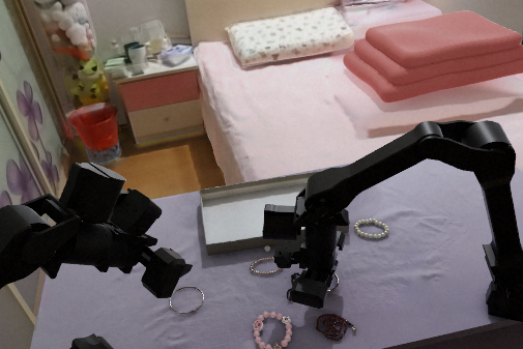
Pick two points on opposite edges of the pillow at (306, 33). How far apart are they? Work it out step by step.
Physical size ≈ 69.2 cm
Opposite edges: (231, 46), (348, 26)
Apparent size = √((348 − 231)² + (46 − 26)²) = 119 px
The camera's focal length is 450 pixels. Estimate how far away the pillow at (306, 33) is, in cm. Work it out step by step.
Distance from the camera = focal length × physical size / apparent size = 450 × 69.2 / 119 = 261.7 cm
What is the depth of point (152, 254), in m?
0.613
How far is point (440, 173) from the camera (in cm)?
119.4
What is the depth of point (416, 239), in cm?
101.4
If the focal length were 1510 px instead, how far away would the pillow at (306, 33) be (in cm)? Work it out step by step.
Distance from the camera = focal length × physical size / apparent size = 1510 × 69.2 / 119 = 878.1 cm
